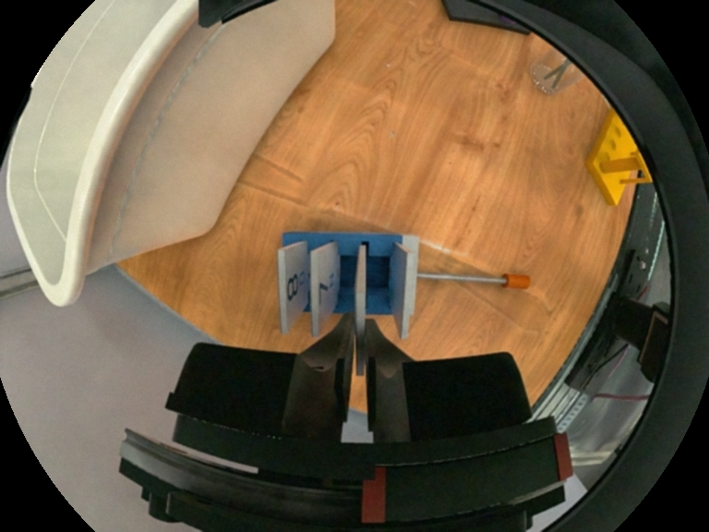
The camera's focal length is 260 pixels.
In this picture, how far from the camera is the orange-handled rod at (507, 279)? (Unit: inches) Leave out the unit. 9.0
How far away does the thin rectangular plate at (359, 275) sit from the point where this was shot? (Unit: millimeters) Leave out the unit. 143
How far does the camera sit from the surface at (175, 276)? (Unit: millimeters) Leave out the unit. 258
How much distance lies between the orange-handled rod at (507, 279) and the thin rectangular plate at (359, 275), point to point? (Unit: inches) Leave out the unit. 6.9
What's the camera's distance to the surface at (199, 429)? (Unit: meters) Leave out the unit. 0.026
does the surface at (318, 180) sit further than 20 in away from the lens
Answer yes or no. No
